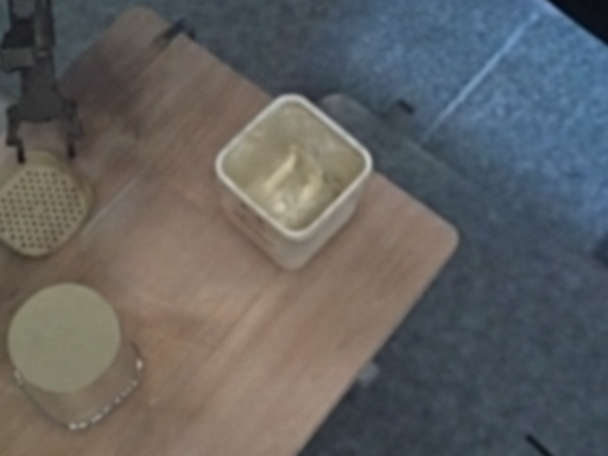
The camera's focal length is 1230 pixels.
Q: Answer this for the image: the cream bin seen at (56, 368) closer to the camera than the surface at (144, 161)?
a: No b: Yes
A: b
Q: camera to the cream perforated strainer tray seen at (56, 202) distance pls
a: 0.37 meters b: 1.68 meters c: 0.61 meters d: 1.02 meters
A: b
Q: What's the camera depth reading for the surface at (401, 208)?
a: 0.90 meters b: 1.70 meters
A: b
Q: Need depth of the surface at (192, 308) from the camera.
a: 1.64 meters b: 1.05 meters
A: a
Q: how far away is the surface at (2, 420) from the camera in this shot
a: 1.57 meters b: 3.42 meters
A: a
Q: The surface at (234, 218) is how far from the camera?
a: 2.73 meters b: 1.66 meters
A: b
Q: what is distance of the surface at (254, 107) to the camera
a: 1.75 meters b: 8.26 meters c: 17.93 meters d: 3.80 meters
A: a
